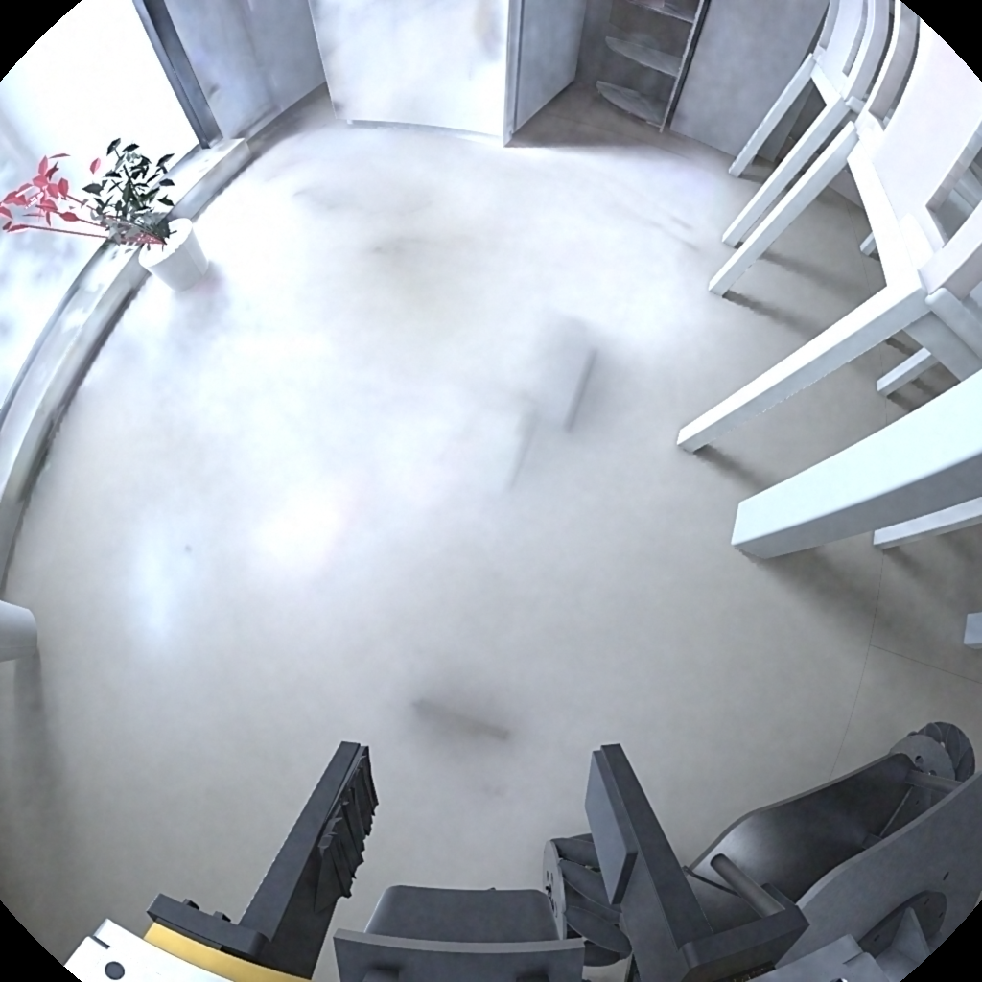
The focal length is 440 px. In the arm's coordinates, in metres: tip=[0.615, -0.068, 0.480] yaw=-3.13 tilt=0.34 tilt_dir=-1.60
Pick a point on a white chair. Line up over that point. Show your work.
White chair: at (920, 277)
Spot straight below the gripper: (483, 653)
Error right in the picture ≈ 0.345 m
Error up in the picture ≈ 0.275 m
Picture right, in the arm's axes = (cos(yaw), sin(yaw)) = (cos(-3.13), sin(-3.13)) = (-1.000, -0.012)
Picture up, in the arm's axes = (-sin(yaw), cos(yaw)) = (0.012, -1.000)
Move = error right × picture right + error up × picture up = 0.345 × (-1.000, -0.012) + 0.275 × (0.012, -1.000) = (-0.342, -0.279) m
Target = tip + move = (0.615, -0.068) + (-0.342, -0.279) = (0.273, -0.347) m
Length of the move = √((-0.342)² + (-0.279)²) = 0.441 m
Already lined up (within 0.02 m)? 0.441 ≥ 0.02, so no
